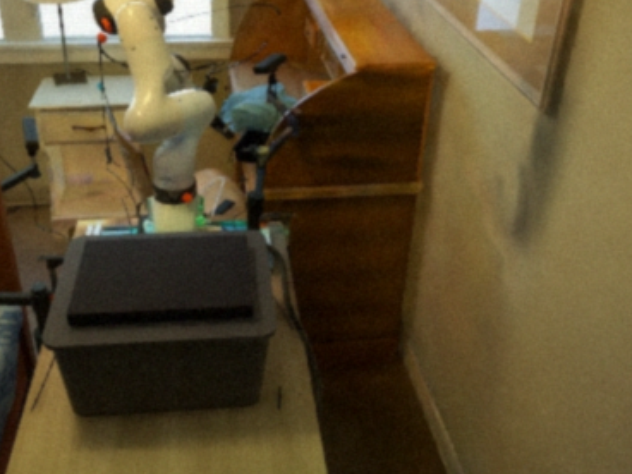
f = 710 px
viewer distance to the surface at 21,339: 2.11 m
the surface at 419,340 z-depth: 2.62 m
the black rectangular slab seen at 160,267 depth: 1.50 m
